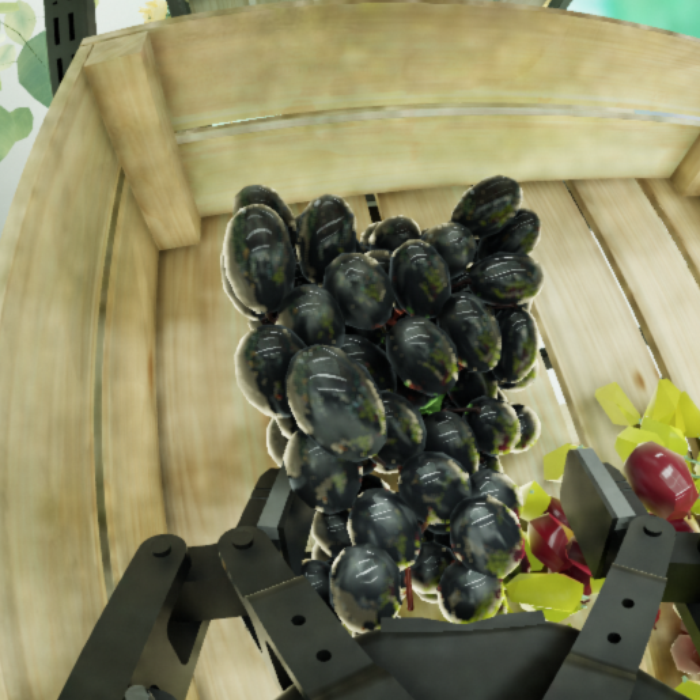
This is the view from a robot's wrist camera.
Relative to the camera, point (373,428) sits at a depth of 10 cm.
From the look of it, point (492,559) is 11 cm from the camera.
Between point (555,158) and point (242,487), the one that lies farther from the camera is point (555,158).
The image puts point (591,330) at a depth of 25 cm.
Point (454,644) appears at a camera distance of 7 cm.
As the crow flies, point (373,428) to point (256,82) is 19 cm.
Looking through the camera, point (256,82) is about 20 cm away.
The distance of point (454,644) from point (555,158) is about 31 cm.
